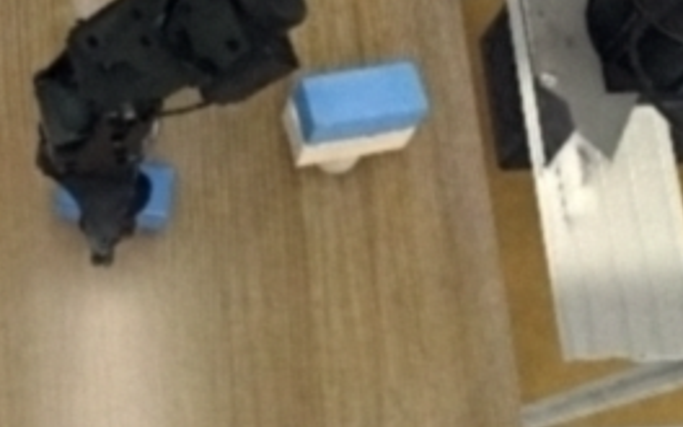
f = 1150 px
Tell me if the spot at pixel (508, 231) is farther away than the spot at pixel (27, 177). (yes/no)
Yes
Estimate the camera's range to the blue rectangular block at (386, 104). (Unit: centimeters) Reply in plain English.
58.2 cm or so.
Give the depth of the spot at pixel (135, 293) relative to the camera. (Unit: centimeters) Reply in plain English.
Depth: 62.2 cm.
